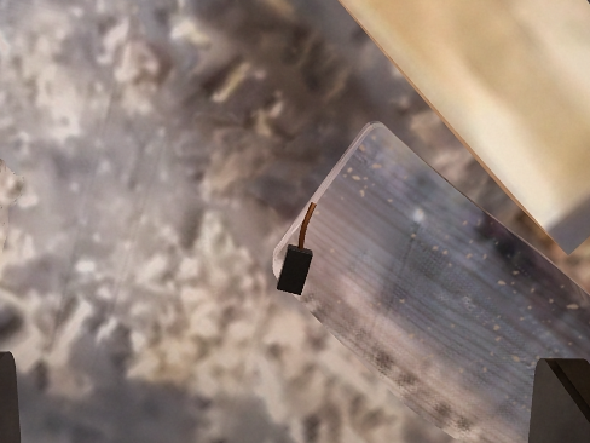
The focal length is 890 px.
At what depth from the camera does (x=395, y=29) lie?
20.6 cm

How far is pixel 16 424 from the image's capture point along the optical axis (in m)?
0.146

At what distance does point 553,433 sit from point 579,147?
0.096 m

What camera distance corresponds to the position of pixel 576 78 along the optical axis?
0.688 ft

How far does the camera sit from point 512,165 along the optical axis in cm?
21.5

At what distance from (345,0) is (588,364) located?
10.3 cm

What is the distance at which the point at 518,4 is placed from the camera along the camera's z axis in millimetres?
205

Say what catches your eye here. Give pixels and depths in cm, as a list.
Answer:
- small dark carbon brush (294, 270): 27.5 cm

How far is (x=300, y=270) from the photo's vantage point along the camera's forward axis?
10.84 inches

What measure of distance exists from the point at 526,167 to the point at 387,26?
48 mm

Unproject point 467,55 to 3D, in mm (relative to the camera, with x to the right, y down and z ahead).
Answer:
(40, -38, 208)

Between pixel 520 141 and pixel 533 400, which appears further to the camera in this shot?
pixel 520 141

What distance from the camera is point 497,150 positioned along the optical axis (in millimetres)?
214

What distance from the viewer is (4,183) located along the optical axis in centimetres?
28.8

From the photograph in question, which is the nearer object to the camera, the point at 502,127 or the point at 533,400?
the point at 533,400

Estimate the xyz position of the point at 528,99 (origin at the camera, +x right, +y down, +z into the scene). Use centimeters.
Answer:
(5.5, -2.8, 21.1)
